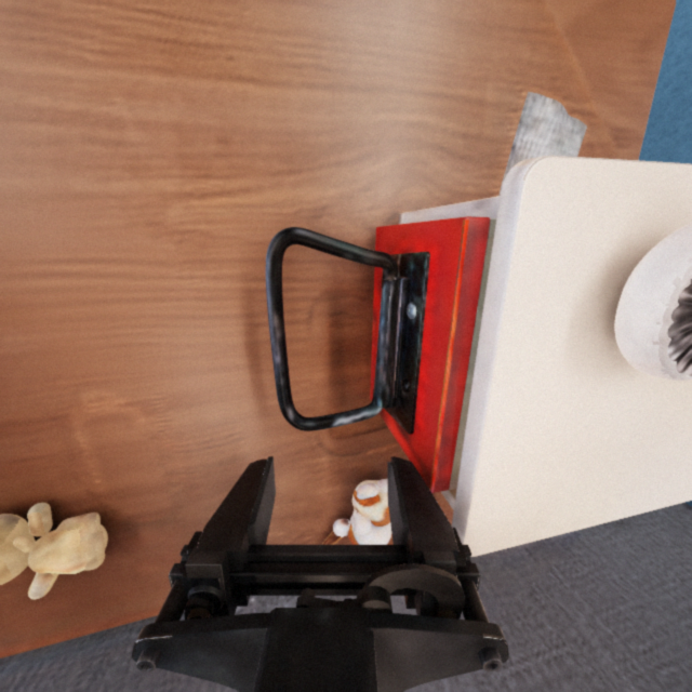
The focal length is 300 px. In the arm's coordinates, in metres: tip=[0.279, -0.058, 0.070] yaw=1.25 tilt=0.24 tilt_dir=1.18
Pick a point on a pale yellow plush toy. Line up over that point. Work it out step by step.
Pale yellow plush toy: pixel (70, 551)
Going straight down, the gripper lands at: (312, 406)
Gap right in the picture ≈ -0.144 m
Gap up in the picture ≈ -0.062 m
Picture right, in the arm's axes = (cos(yaw), sin(yaw)) = (cos(1.25), sin(1.25)) = (0.315, 0.949)
Picture up, in the arm's axes = (-sin(yaw), cos(yaw)) = (-0.949, 0.315)
Move = gap right × picture right + gap up × picture up = -0.144 × (0.315, 0.949) + (-0.062) × (-0.949, 0.315) = (0.013, -0.156) m
Goal = tip + move = (0.279, -0.058) + (0.013, -0.156) = (0.292, -0.214) m
Distance to move = √(0.013² + (-0.156)²) = 0.157 m
Already lined up (within 0.02 m)? 0.157 ≥ 0.02, so no
